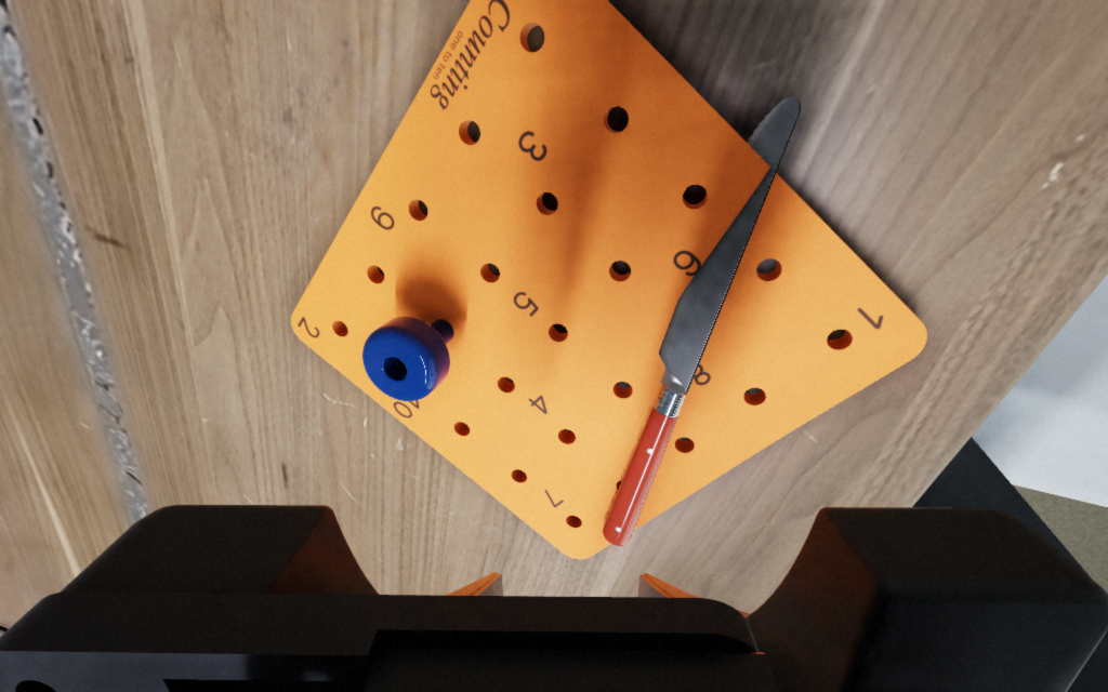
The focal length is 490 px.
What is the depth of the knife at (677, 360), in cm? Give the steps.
Actual span ≈ 20.4 cm
Edge pixels: (606, 540), (781, 100)
Span in pixels = sqrt((781 - 606)^2 + (540 - 100)^2) = 474 px
Distance = focal length * actual span / span in pixels = 490 * 20.4 / 474 = 21.1 cm
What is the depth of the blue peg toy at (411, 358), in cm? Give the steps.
Actual span ≈ 3.5 cm
Edge pixels: (362, 355), (449, 362)
Span in pixels = sqrt((449 - 362)^2 + (362 - 355)^2) = 87 px
Distance = focal length * actual span / span in pixels = 490 * 3.5 / 87 = 19.7 cm
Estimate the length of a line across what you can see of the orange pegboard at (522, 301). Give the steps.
Actual span ≈ 20.7 cm
Edge pixels: (437, 451), (663, 56)
Span in pixels = sqrt((663 - 437)^2 + (451 - 56)^2) = 455 px
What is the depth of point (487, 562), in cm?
31.3
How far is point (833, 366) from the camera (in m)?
0.195
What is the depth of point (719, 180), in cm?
17.6
